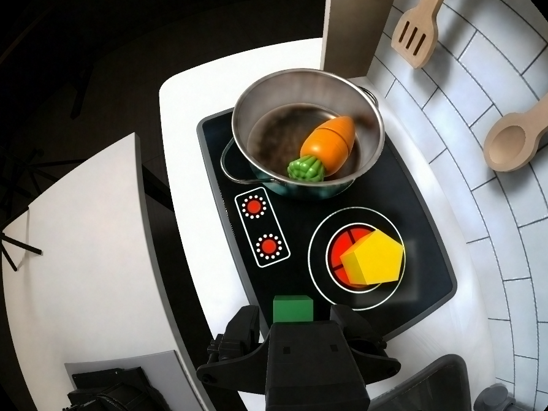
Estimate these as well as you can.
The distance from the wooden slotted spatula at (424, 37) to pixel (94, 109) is 163.0 cm.
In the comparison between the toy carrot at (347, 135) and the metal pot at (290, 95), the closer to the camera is the toy carrot.
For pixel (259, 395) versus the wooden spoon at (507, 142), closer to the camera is the wooden spoon at (507, 142).
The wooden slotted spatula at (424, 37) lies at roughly 11.7 cm from the camera.
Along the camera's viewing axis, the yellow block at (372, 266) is 13.8 cm out.
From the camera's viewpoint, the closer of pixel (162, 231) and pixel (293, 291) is pixel (293, 291).
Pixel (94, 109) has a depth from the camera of 103.0 cm.
